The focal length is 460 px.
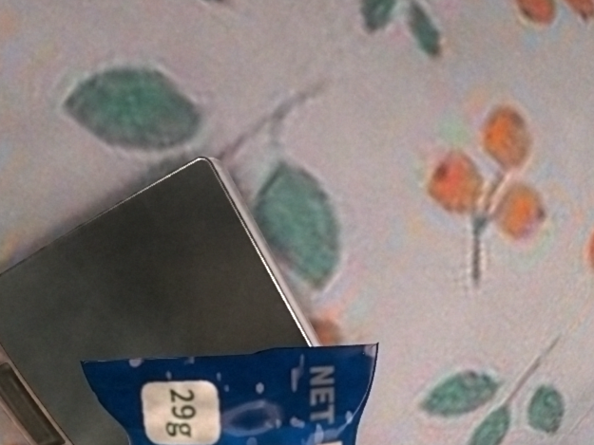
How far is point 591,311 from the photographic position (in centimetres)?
17.4

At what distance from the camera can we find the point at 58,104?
0.137 meters

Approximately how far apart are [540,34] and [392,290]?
0.113 metres

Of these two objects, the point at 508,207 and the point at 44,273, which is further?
the point at 508,207

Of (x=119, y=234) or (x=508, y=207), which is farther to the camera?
(x=508, y=207)

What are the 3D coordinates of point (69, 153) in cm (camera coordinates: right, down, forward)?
(-7.6, -2.4, 14.1)

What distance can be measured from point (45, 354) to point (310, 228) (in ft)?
0.332

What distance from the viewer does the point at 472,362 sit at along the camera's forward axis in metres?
0.171

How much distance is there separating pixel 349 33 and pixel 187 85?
0.184ft

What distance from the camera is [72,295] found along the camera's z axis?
13.3cm

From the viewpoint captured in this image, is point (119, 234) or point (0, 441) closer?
point (119, 234)

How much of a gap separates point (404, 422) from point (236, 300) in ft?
0.302

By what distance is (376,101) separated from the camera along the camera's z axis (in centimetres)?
14.9

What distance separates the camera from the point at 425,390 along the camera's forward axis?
0.560 ft

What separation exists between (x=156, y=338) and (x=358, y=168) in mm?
86

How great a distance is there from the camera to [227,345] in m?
0.141

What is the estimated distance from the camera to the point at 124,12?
13.4 centimetres

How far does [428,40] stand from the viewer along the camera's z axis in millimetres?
147

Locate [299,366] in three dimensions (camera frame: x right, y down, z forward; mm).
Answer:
(1, 29, 91)

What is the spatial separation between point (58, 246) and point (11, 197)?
3.3 centimetres

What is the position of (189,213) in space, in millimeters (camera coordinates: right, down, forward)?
(-31, -3, 132)
